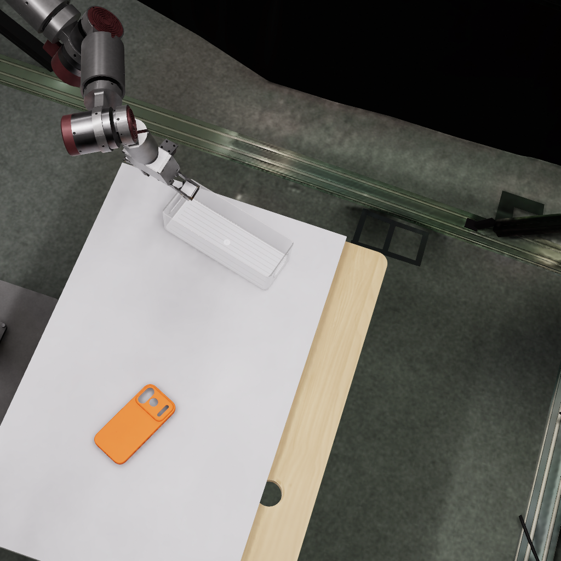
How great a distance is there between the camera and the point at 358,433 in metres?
2.48

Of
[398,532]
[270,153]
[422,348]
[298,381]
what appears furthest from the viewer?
[270,153]

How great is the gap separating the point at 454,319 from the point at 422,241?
0.822 feet

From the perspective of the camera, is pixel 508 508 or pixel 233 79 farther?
pixel 233 79

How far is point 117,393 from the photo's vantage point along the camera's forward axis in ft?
5.89

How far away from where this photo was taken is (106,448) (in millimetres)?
1740

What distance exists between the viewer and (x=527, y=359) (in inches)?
102.65

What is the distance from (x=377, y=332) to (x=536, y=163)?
760 millimetres

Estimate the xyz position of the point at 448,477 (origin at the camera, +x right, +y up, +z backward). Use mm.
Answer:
(435, -510, -2454)

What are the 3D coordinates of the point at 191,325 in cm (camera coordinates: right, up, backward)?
(-17.5, -8.9, -186.5)

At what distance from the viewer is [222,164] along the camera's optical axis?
9.108ft

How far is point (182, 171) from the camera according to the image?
2.75m

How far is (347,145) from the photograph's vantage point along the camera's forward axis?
2840 millimetres

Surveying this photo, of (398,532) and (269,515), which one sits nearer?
(269,515)

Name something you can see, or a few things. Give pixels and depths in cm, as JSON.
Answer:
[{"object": "clear plastic tray", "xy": [213, 224], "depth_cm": 195.4}, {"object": "orange phone case", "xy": [126, 427], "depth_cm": 175.9}]

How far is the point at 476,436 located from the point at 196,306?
99.3cm

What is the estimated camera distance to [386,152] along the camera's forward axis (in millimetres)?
2842

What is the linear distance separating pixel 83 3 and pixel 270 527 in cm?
190.5
